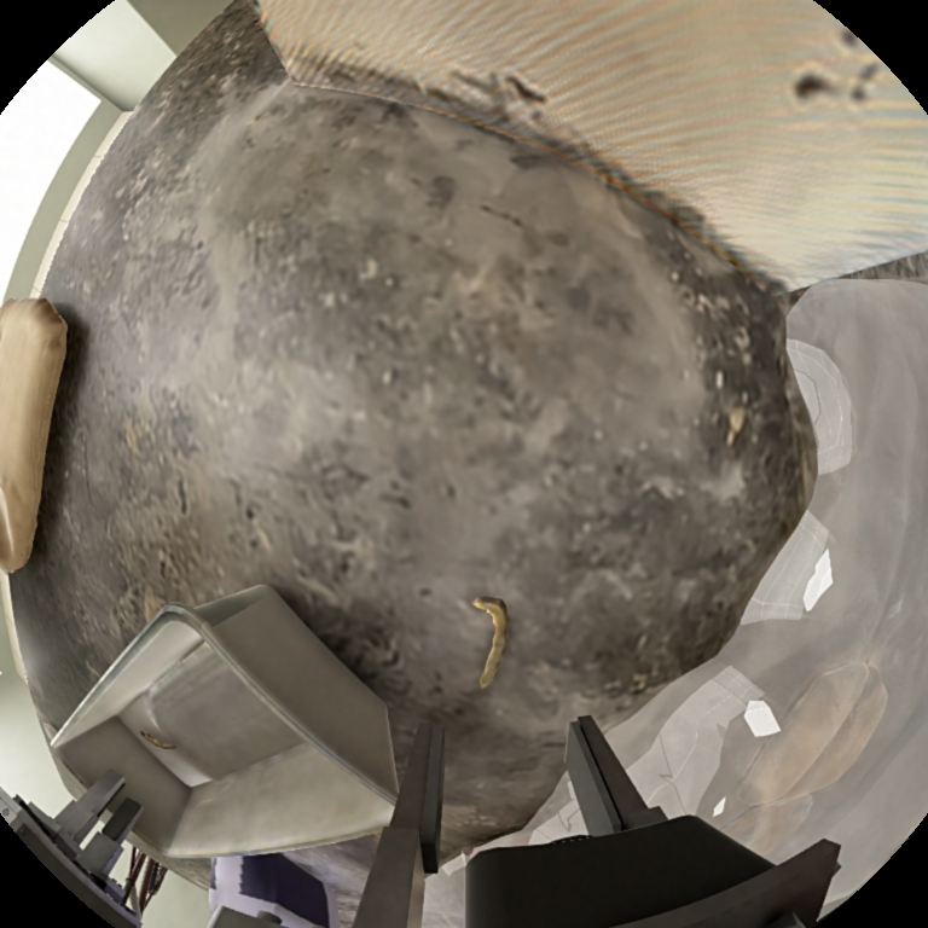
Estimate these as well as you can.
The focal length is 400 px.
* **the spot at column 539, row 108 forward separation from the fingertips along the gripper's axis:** 32 millimeters
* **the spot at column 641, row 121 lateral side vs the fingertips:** Right
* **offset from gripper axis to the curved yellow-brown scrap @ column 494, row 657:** Right: 3 millimeters, down: 18 millimeters
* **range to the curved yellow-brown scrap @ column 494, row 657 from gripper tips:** 91 millimeters
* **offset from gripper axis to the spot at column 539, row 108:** Right: 21 millimeters, up: 235 millimeters
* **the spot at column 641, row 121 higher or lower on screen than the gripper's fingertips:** Higher
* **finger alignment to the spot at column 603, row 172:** Right: 56 millimeters, up: 221 millimeters
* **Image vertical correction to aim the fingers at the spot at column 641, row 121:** Up
